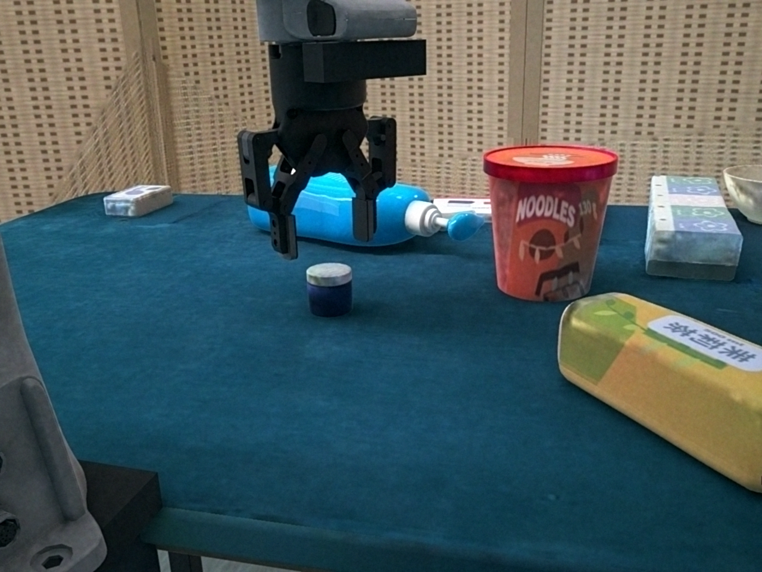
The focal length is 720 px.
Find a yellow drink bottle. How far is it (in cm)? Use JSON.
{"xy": [668, 366], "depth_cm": 40.0}
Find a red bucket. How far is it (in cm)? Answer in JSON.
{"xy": [557, 269], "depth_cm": 62.3}
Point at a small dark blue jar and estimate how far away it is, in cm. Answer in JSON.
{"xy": [323, 305], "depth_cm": 60.9}
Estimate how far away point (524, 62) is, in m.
1.506
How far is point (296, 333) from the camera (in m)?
0.583
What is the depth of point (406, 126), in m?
1.684
